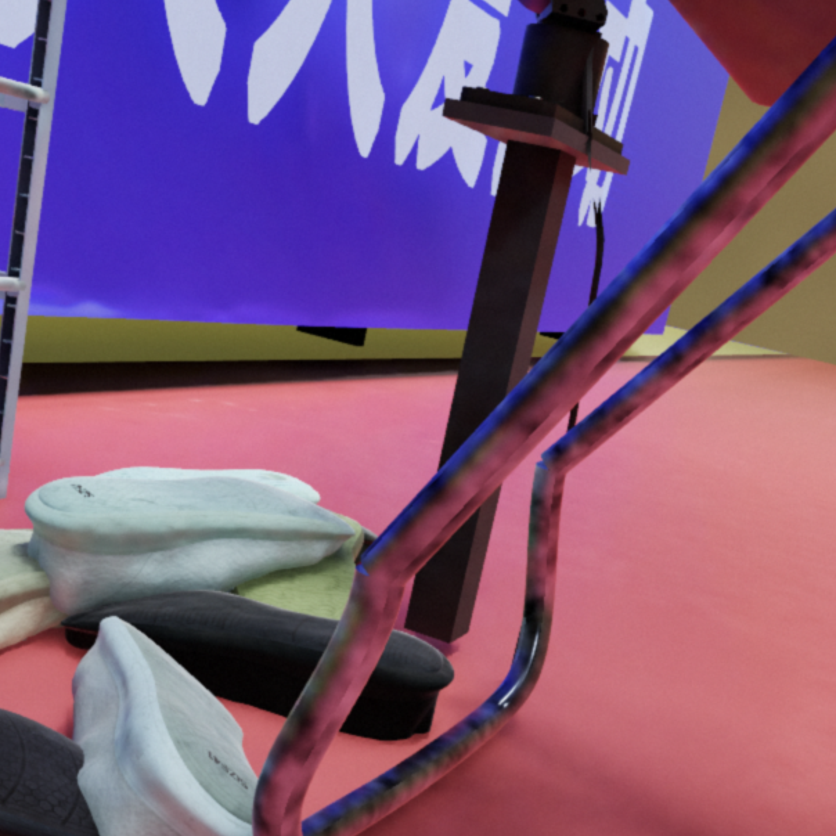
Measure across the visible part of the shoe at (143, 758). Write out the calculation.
Actual size ≈ 8.5 cm
Edges: (84, 762), (244, 753)
Size in the image = √((244 − 84)² + (762 − 753)²) = 160 px
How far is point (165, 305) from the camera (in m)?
1.852
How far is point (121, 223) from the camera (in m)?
1.702
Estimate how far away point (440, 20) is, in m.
2.413
